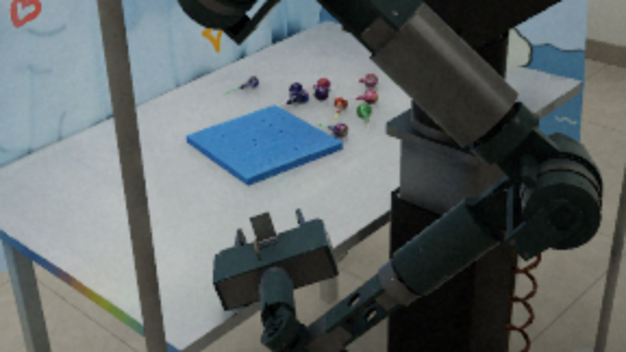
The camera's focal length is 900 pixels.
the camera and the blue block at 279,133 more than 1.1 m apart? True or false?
true
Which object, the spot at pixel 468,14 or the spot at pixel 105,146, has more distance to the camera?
the spot at pixel 105,146
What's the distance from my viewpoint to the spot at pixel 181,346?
around 1.14 m
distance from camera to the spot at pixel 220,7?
around 0.84 m
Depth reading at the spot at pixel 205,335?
around 1.16 m
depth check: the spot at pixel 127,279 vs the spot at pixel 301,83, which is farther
the spot at pixel 301,83
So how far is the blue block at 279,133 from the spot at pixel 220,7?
around 0.77 m
